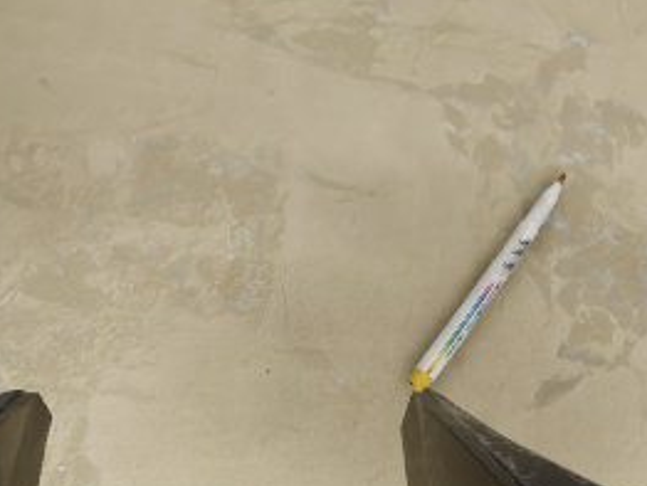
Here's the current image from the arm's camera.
> Can you estimate how far the white pen at pixel <470, 309> is from the surface at <544, 341> (cm)? Roughly is fine. Tell me briefly.
Estimated: 5 cm.
> I need to know: is the white pen at pixel <470, 309> over 70 cm from the camera?
no
> Give the depth of the surface at <475, 25> relative to the camera. Use cm. Roughly is fine. Tell me briefly.
38 cm or so.
> Judge whether the surface at <586, 70> lies more than 85 cm away from the camera.
no
> Depth-wise, which is further back, the surface at <18, 462> or the surface at <611, 77>? Tell me briefly.
The surface at <611, 77>, by depth.
> From where this photo was taken, how far away is the surface at <127, 368> (cm)? Roughly is fine. Tell me briefly.
33 cm.
> Let me know the depth of the surface at <544, 341>. Use cm. Roughly is fine. Tell me briefly.
It's about 37 cm away.
> Give me the depth of the surface at <75, 38>. Use cm. Roughly is fine. Tell me briefly.
Around 33 cm.
